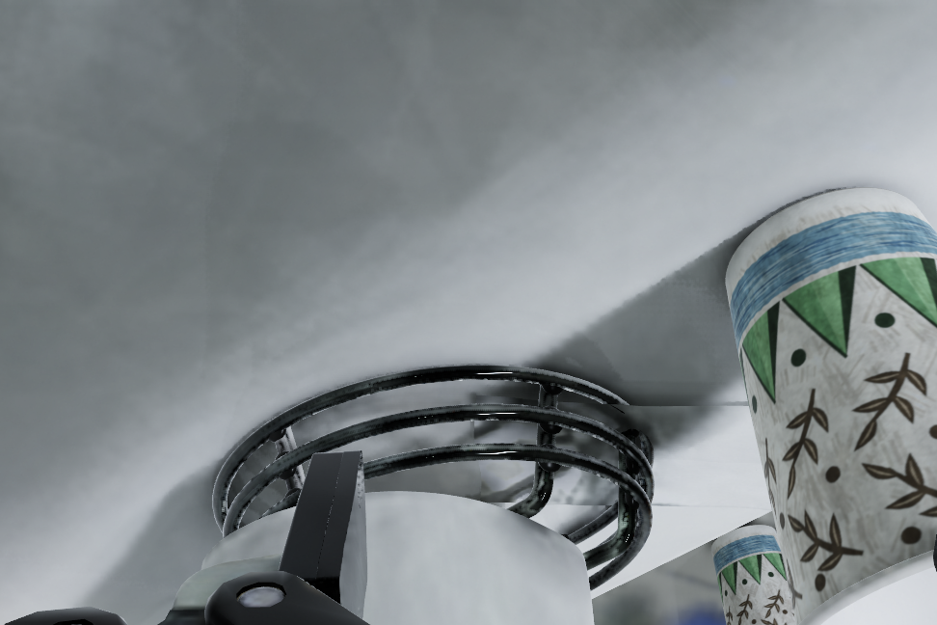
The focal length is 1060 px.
Q: how far are the fingertips from the surface at (579, 111) (cm)? Just the number.
12.0
Ignoring left-right and up-down, how far ahead of the fingers along the gripper's axis is the black wire paper towel holder at (549, 423) (cm)? Just the number.
16.6
Distance of the surface at (298, 367) from the gripper fingertips (cm)? Just the number.
18.1
Is the surface at (517, 446) beyond where the jaws end up after a 34 centimeters advance along their pointing direction?
nope
